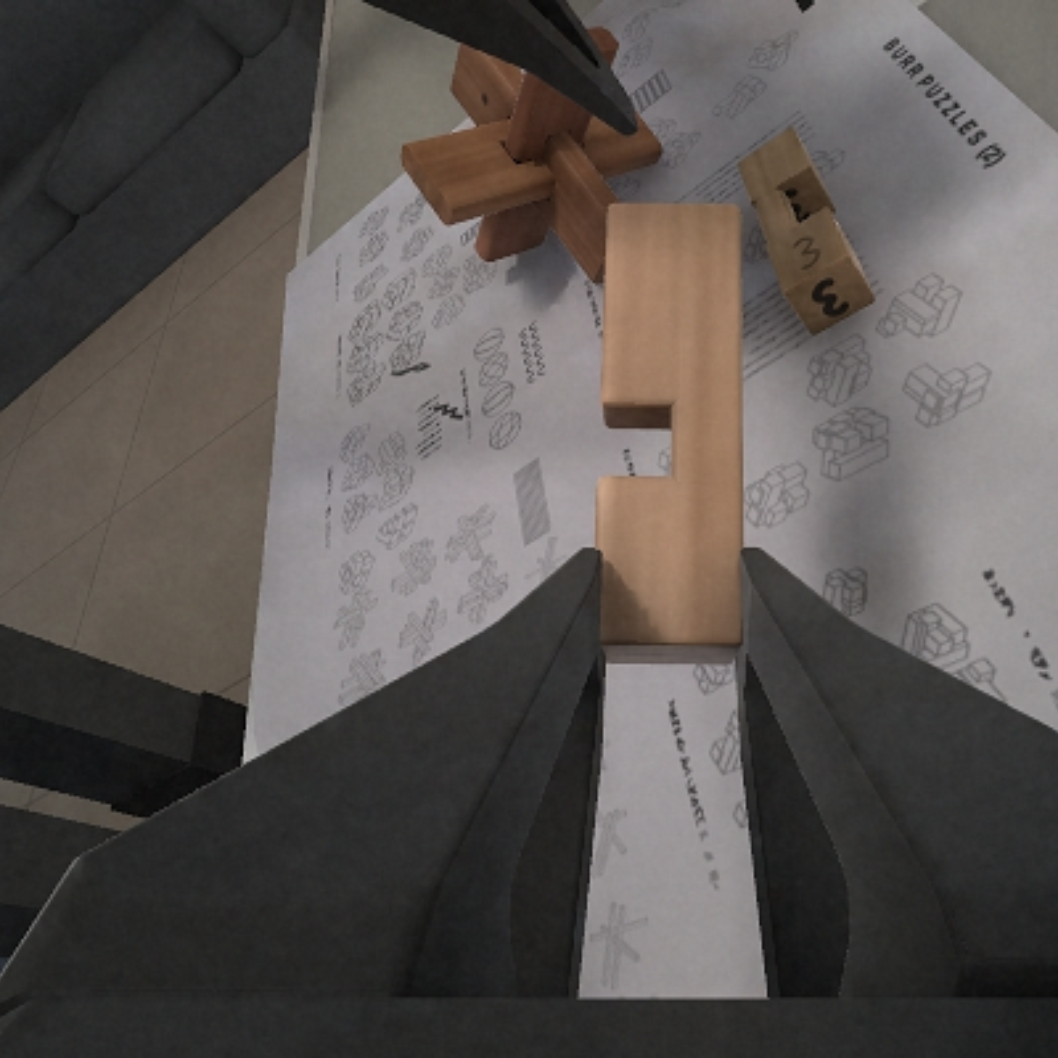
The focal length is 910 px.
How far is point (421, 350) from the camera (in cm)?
35.6
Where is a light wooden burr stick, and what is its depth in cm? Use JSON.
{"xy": [686, 347], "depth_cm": 11.9}
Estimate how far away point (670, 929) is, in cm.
18.5
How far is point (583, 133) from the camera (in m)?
0.297
